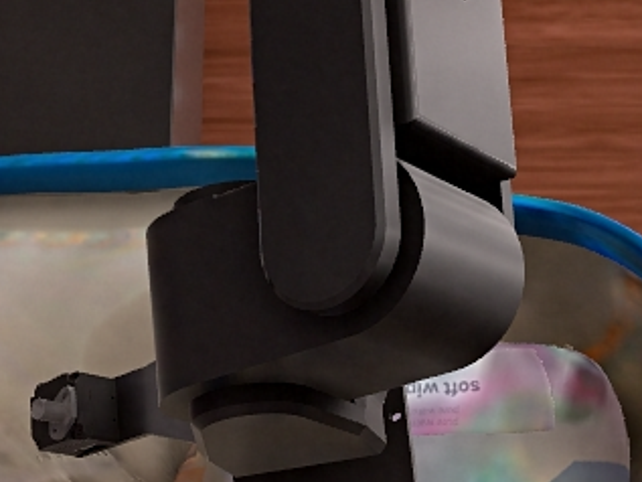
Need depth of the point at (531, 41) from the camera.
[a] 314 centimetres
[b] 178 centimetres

[b] 178 centimetres

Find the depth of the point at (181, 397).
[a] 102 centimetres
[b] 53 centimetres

[b] 53 centimetres

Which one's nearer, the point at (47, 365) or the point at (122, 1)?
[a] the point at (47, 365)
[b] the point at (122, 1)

[a] the point at (47, 365)

